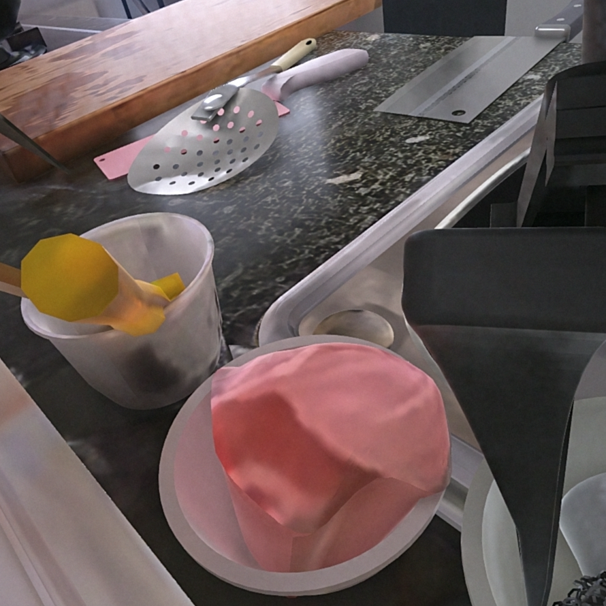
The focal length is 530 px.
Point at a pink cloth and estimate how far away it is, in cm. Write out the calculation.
Position in the image: (312, 442)
Opposite edges: (226, 478), (446, 423)
Size in pixels = √((446 − 226)² + (478 − 423)²) = 227 px
True size ≈ 6.4 cm
Depth = focal length × true size ÷ size in pixels = 530 × 6.4 ÷ 227 = 14.9 cm
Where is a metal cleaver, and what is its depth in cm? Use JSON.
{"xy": [436, 94], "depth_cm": 43.5}
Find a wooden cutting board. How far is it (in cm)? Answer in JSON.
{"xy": [85, 71], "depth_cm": 61.8}
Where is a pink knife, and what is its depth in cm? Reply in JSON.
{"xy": [351, 59], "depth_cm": 51.4}
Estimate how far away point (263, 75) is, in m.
0.473
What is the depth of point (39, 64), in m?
0.699
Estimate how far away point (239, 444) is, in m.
0.146
